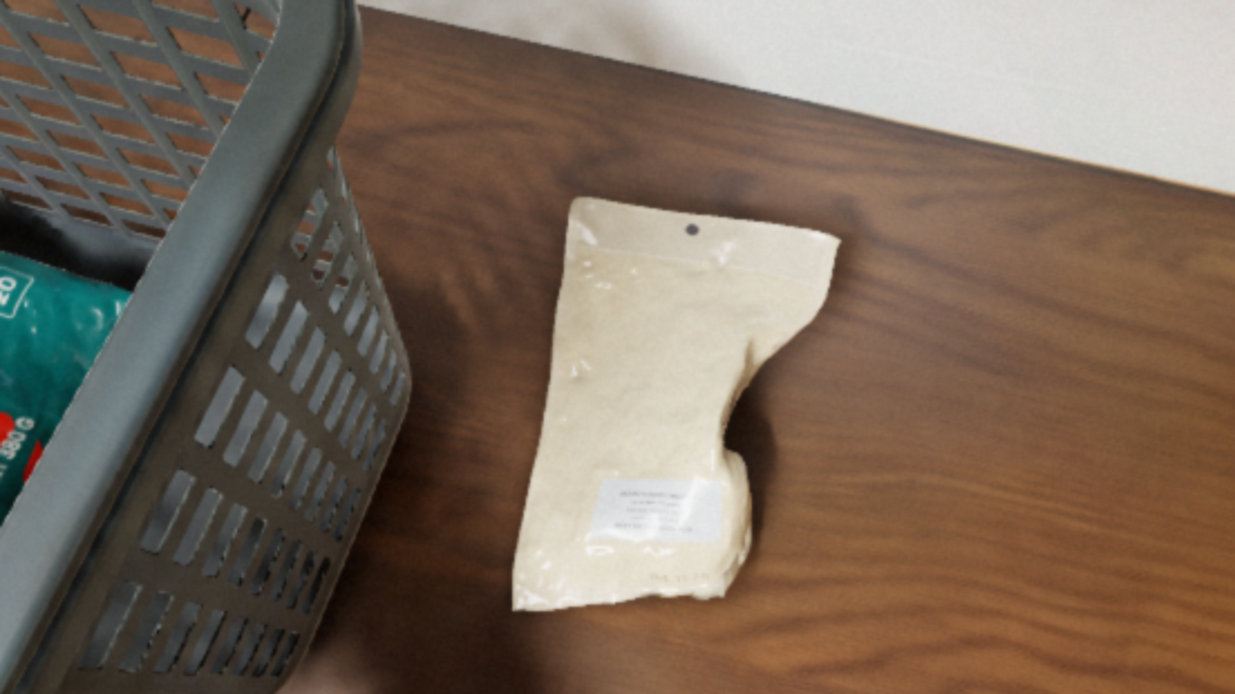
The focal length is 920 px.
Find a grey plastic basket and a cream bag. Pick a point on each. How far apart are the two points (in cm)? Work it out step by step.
Grey plastic basket: pixel (231, 453), depth ≈ 47.5 cm
Cream bag: pixel (600, 491), depth ≈ 47.0 cm
Gap in the image plane ≈ 19.2 cm
Depth gap = 47.5 − 47.0 = 0.5 cm
Distance = √(gap in the image plane² + depth gap²) = √(19.2² + 0.5²) = 19.2 cm
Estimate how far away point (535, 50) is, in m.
0.61
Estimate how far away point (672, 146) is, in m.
0.58
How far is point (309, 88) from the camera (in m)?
0.25
